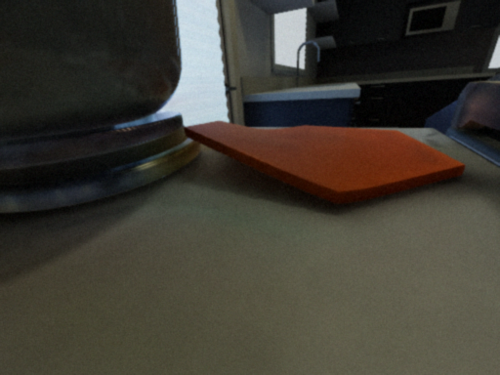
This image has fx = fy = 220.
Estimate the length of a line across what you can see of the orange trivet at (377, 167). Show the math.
True size ≈ 12.4 cm
Edges: (235, 159), (462, 172)
Apparent size = √((462 - 235)² + (172 - 159)²) = 227 px
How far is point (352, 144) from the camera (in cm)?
17.3
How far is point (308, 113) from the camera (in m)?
1.213
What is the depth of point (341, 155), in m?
0.148
